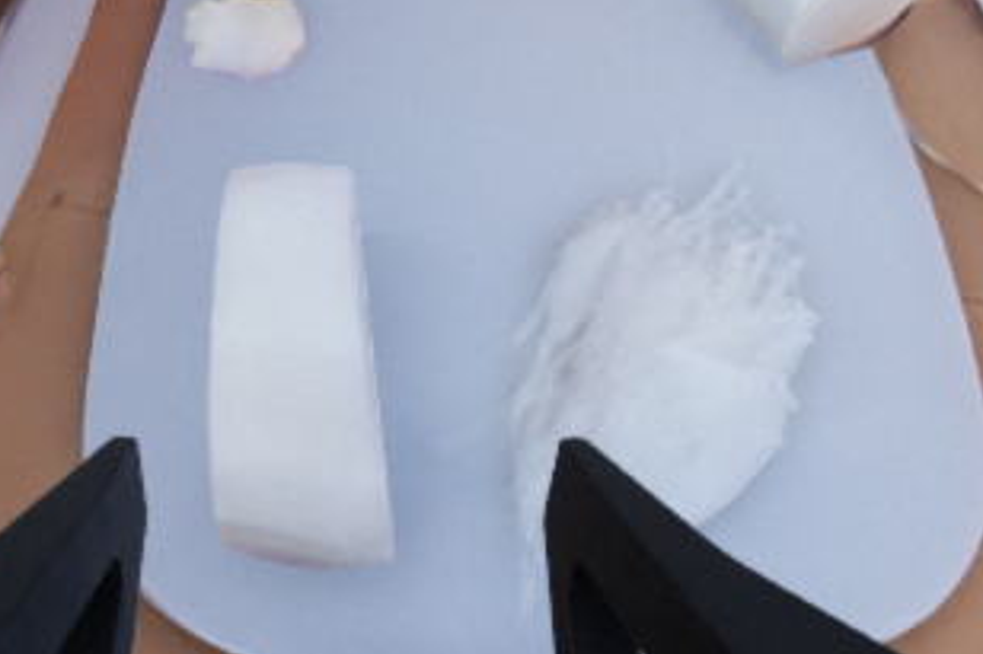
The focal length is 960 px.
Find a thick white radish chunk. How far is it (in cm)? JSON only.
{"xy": [285, 295], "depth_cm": 14.5}
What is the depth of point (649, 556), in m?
0.08
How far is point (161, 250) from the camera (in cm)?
21.2
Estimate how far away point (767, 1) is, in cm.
23.7
